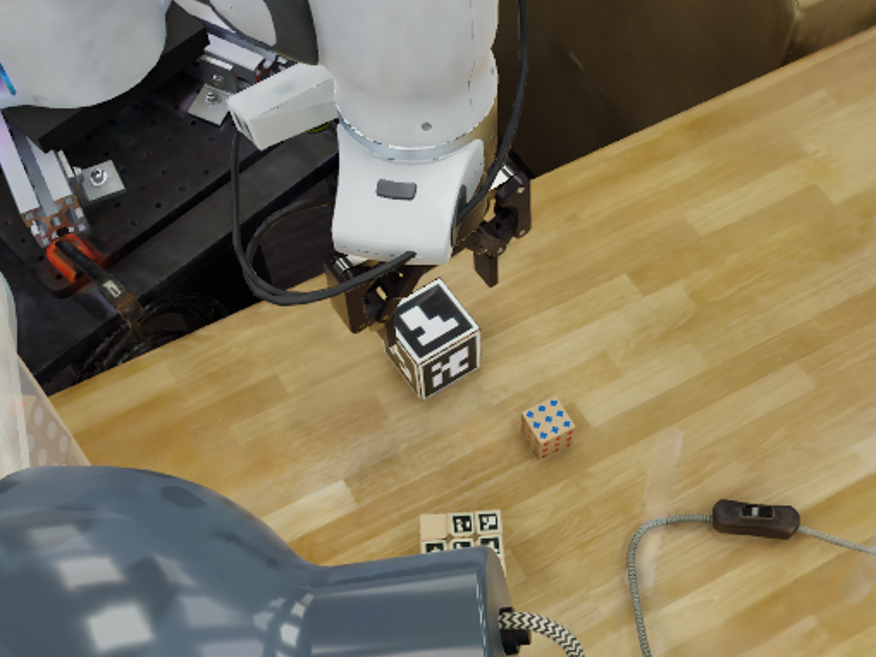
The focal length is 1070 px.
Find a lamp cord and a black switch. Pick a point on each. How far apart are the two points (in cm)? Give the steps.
Lamp cord: at (630, 558), depth: about 75.6 cm
Black switch: at (783, 530), depth: about 75.7 cm
Offset in the image plane: about 11.0 cm
Depth offset = 75.7 - 75.6 = 0.1 cm
Straight-line distance = sqrt(offset in the image plane^2 + depth offset^2) = sqrt(11.0^2 + 0.1^2) = 11.0 cm
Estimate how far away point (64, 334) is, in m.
0.865
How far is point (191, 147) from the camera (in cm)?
93.0
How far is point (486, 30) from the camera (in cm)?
51.1
